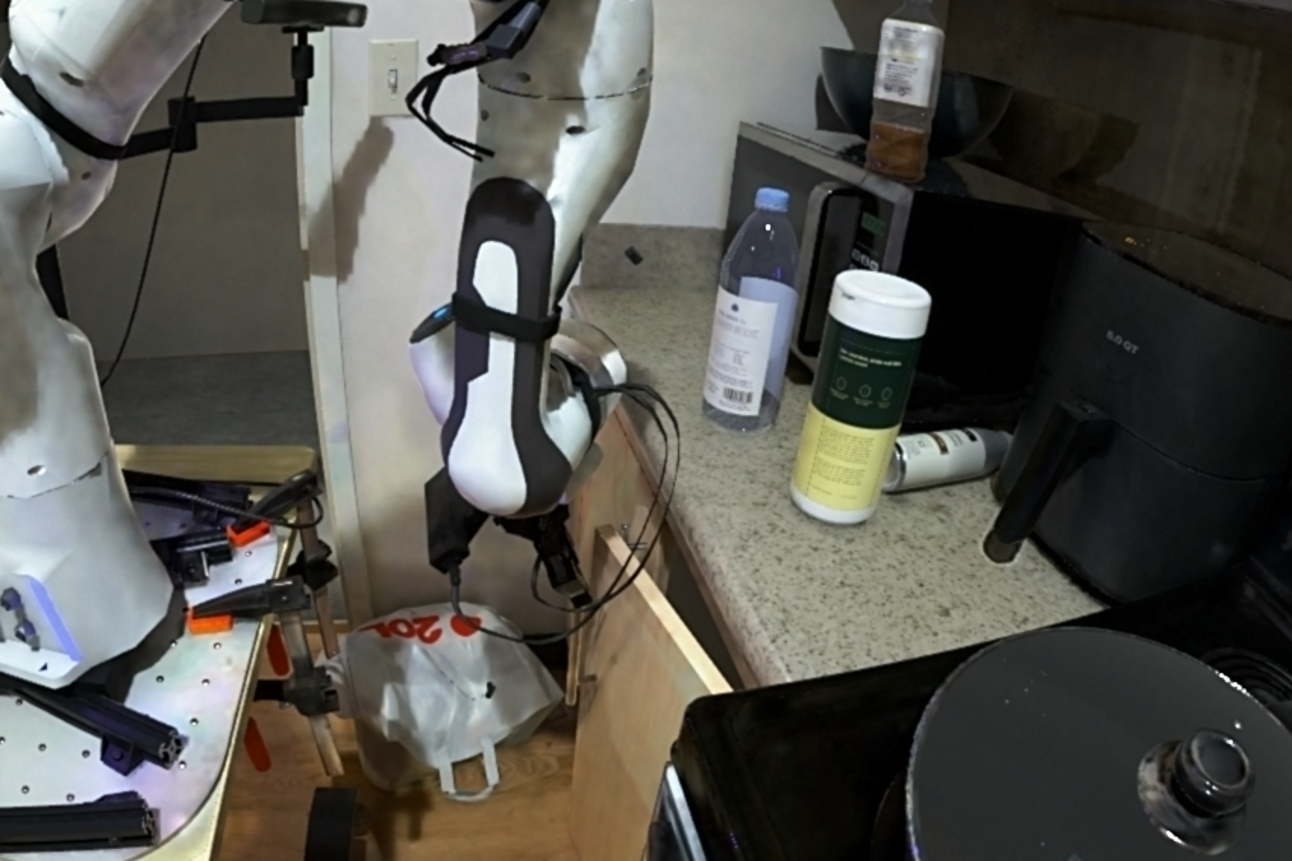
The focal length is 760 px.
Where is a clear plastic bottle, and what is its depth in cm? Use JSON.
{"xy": [763, 290], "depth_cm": 70.5}
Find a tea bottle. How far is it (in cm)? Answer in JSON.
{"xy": [904, 40], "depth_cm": 62.8}
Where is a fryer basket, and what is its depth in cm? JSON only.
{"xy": [1074, 461], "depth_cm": 58.1}
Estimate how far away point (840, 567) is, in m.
0.604
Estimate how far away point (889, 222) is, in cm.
69.8
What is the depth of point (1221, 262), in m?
0.530
